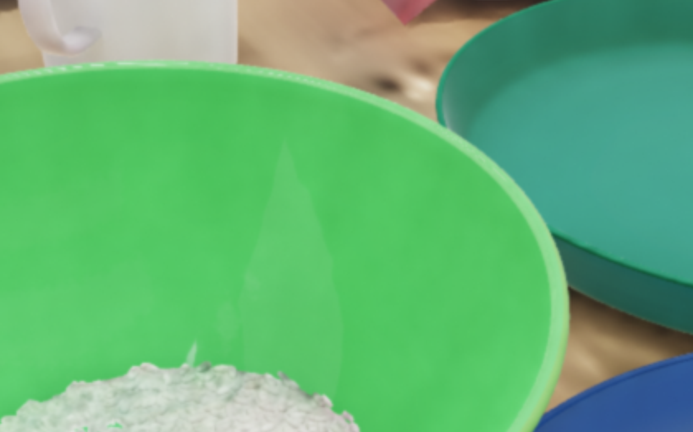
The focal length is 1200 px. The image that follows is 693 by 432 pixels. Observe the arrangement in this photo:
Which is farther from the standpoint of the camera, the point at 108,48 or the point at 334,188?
the point at 108,48

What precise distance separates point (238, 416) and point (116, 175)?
6.1 cm

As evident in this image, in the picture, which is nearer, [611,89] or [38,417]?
[38,417]

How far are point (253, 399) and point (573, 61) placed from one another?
0.665 feet

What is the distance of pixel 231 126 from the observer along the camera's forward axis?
0.264 meters

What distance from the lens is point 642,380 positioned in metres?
0.251

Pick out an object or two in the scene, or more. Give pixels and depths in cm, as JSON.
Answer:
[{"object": "green bowl", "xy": [78, 211], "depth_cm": 26.7}]

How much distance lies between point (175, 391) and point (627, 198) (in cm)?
14.5

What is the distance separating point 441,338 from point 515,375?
0.118ft

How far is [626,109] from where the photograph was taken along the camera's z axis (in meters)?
0.386

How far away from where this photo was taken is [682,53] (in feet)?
1.378

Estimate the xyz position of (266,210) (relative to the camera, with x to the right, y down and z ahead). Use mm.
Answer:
(-18, -1, 264)

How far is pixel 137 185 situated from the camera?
0.881 feet

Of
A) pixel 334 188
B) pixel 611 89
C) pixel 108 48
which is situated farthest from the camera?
pixel 611 89

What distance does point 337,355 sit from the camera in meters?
0.254

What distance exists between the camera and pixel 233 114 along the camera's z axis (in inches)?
10.36

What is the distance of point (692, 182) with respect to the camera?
0.348 metres

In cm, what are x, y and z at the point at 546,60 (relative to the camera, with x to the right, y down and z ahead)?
(6.6, -5.2, 40.9)
